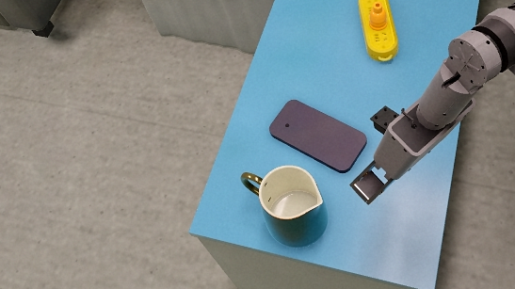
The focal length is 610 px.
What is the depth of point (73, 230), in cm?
200.4
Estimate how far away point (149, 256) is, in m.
1.911
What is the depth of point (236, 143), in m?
1.096
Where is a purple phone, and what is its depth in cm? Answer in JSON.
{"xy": [302, 120], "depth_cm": 108.4}
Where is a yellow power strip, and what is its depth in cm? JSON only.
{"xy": [379, 48], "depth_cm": 112.1}
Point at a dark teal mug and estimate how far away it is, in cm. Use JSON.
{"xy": [308, 213], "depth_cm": 88.6}
